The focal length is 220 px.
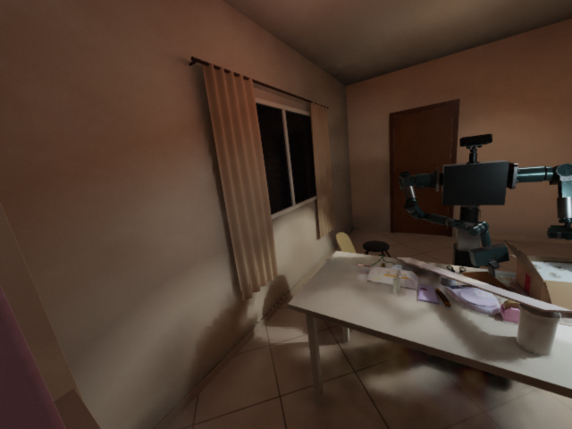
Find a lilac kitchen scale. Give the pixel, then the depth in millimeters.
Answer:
(458, 291), 1146 millimeters

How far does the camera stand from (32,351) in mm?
199

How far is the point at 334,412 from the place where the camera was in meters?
1.362

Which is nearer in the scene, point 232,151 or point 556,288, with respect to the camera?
point 556,288

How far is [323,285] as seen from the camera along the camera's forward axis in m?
1.406

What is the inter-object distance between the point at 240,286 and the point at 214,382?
0.707m

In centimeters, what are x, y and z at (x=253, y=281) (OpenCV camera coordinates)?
(-28.9, 59.0, 193.9)

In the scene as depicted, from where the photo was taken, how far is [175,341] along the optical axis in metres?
1.430

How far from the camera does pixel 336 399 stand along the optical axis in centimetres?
143.1

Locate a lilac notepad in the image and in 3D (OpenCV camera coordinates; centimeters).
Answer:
[424, 295], at (75.0, 43.7, 118.1)

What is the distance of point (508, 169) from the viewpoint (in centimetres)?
130.5

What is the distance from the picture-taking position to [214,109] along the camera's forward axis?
1.543m

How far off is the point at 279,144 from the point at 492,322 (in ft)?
6.798

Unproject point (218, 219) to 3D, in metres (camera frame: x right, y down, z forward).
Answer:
(-0.522, 0.038, 1.694)

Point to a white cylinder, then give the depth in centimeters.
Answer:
(533, 332), 79.3 centimeters

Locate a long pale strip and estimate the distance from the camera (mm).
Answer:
(537, 305), 786 mm

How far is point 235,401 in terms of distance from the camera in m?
1.495

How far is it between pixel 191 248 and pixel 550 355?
1782 mm

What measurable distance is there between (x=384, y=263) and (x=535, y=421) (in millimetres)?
1095

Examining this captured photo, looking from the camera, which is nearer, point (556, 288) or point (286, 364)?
point (556, 288)

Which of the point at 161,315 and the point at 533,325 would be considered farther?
the point at 161,315
